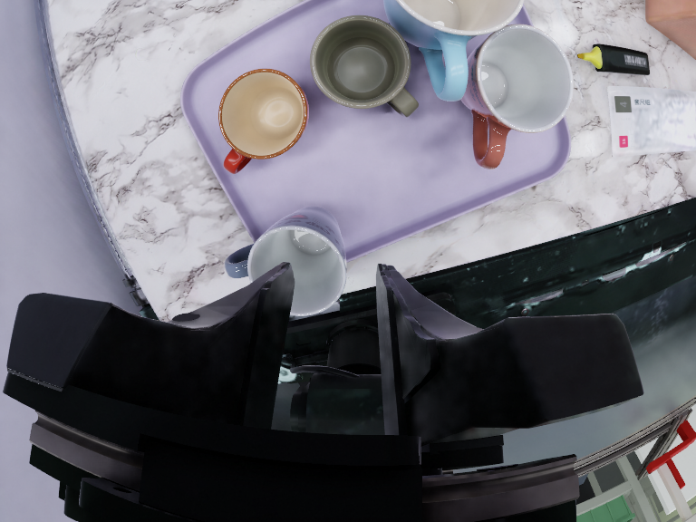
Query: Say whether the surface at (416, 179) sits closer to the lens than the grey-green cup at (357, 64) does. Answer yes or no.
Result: No
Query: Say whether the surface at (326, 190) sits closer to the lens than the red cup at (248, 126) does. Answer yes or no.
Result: No
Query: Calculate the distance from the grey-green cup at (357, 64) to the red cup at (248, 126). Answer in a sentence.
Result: The straight-line distance between the grey-green cup at (357, 64) and the red cup at (248, 126) is 4.0 inches.
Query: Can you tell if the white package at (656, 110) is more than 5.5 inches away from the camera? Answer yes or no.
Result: Yes
